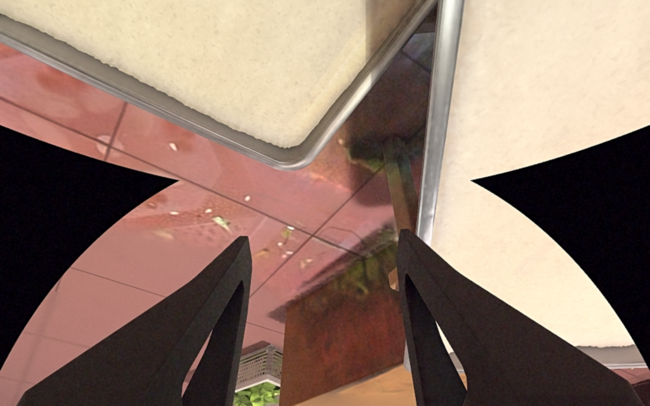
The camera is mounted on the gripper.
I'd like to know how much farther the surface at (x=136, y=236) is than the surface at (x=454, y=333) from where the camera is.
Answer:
Roughly 735 mm.
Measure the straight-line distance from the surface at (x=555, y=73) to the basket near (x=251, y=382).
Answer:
Roughly 1057 mm.
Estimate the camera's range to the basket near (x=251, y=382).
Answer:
Roughly 1069 mm.
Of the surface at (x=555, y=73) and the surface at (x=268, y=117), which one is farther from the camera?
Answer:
The surface at (x=268, y=117).
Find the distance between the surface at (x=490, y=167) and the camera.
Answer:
Roughly 300 mm.
